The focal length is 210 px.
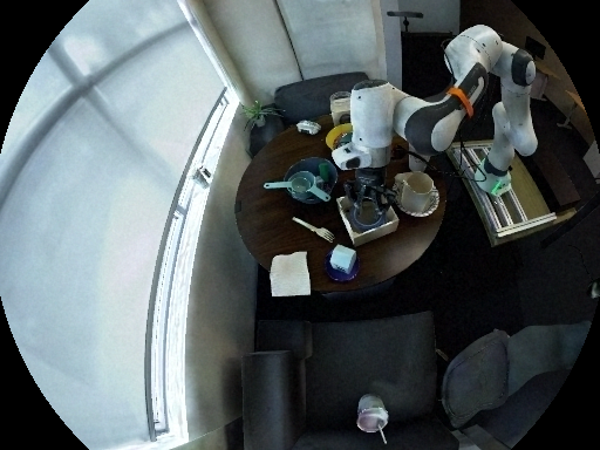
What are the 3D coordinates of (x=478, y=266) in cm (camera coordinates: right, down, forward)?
(141.6, 33.0, 124.1)

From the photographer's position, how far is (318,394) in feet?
3.079

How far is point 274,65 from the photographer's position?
165.5cm

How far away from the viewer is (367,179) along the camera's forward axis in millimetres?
453

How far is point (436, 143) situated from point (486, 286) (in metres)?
1.611

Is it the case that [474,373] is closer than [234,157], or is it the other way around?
[474,373]

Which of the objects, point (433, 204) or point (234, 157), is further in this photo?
point (234, 157)

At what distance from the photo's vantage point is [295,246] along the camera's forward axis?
629 millimetres

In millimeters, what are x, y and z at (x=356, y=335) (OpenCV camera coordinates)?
(321, 625, 1057)

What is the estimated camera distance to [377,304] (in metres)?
1.377

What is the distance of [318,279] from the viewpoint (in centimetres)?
56.4

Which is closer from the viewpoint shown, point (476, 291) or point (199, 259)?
point (199, 259)

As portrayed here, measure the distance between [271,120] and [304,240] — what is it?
159.9cm

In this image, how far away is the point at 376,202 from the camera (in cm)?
50.2

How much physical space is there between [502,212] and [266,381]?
1266 mm

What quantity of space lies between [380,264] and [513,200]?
82.8cm

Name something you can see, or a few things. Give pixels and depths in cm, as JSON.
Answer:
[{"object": "chair", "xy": [466, 384], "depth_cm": 65.5}, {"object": "teal utensil", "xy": [318, 191], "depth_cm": 60.7}, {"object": "dark bowl", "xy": [313, 168], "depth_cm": 71.1}, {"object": "small green plant", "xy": [259, 121], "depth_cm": 176.2}, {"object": "napkin", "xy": [281, 275], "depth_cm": 59.1}]

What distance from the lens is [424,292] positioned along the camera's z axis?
4.295ft
